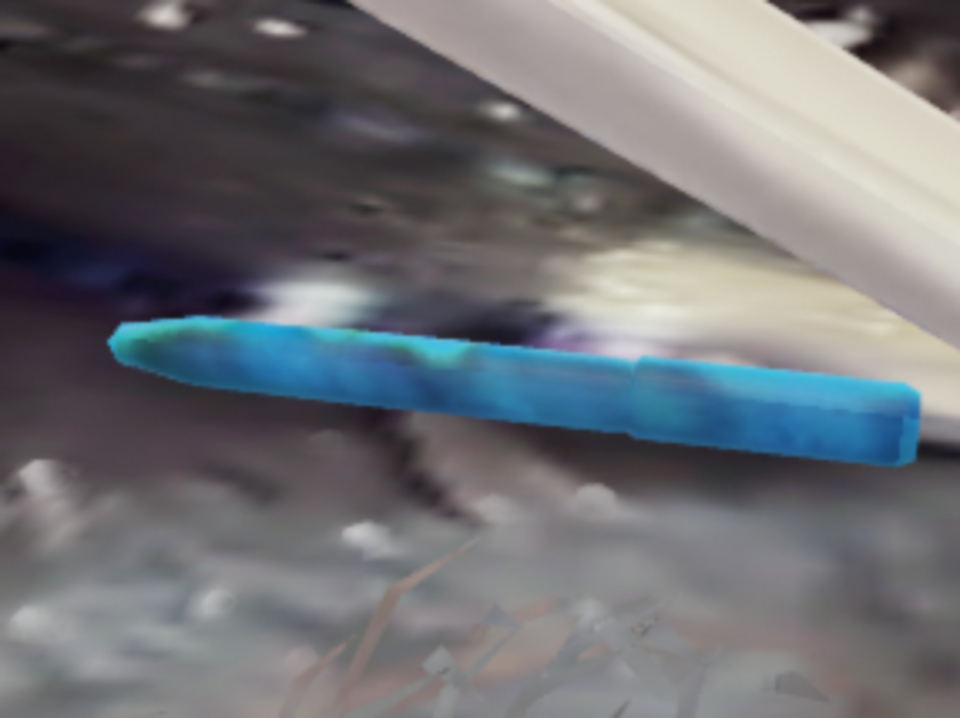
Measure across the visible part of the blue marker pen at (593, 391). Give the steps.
True size ~ 12.2 cm
Endpoints: (108, 341), (919, 426)
Size in pixels = sqrt((919 - 108)**2 + (426 - 341)**2) = 815 px
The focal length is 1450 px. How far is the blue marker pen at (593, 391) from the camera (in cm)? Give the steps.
Depth = focal length * true size / size in pixels = 1450 * 12.2 / 815 = 21.7 cm
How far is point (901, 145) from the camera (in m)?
0.231
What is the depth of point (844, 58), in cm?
25.7
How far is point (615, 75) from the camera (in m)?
0.196
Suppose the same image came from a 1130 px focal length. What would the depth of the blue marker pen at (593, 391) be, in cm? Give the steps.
Depth = focal length * true size / size in pixels = 1130 * 12.2 / 815 = 16.9 cm
